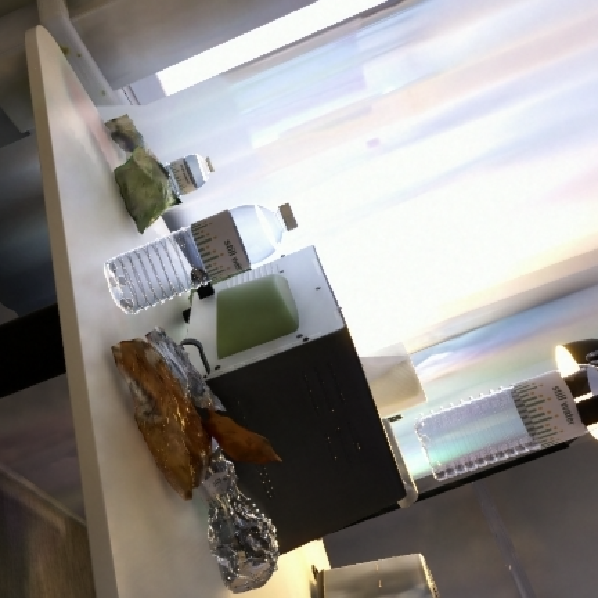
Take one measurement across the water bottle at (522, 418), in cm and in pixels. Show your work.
Physical span: about 6.0 cm
Edge pixels: (512, 385), (532, 449)
Span in pixels = sqrt((532 - 512)^2 + (449 - 385)^2) = 67 px
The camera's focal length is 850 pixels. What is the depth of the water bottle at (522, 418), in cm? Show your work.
Depth = focal length * physical span / span in pixels = 850 * 6.0 / 67 = 76.1 cm
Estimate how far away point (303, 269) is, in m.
1.083
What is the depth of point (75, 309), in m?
0.714
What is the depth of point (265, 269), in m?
1.162
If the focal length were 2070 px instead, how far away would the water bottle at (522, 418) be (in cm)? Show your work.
Depth = focal length * physical span / span in pixels = 2070 * 6.0 / 67 = 185.4 cm
